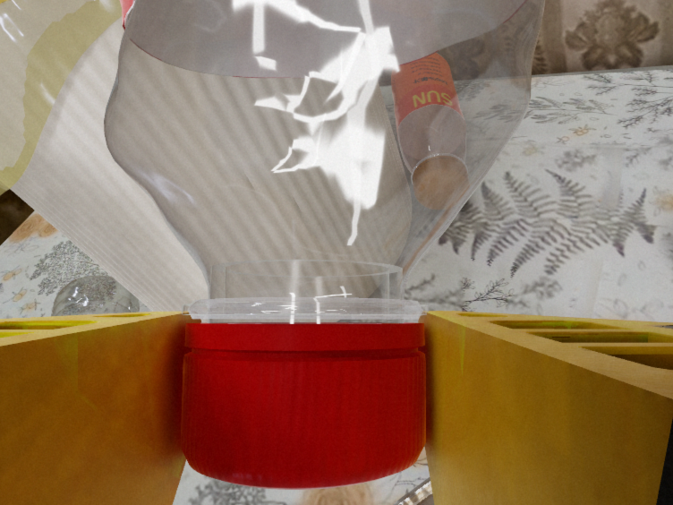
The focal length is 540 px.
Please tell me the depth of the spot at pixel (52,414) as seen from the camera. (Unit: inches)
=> 1.8 inches
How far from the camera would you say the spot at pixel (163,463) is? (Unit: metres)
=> 0.070 metres
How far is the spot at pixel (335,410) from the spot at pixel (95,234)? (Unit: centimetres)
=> 26.3 centimetres
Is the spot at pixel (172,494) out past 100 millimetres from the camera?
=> no
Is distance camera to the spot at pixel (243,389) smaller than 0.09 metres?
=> yes
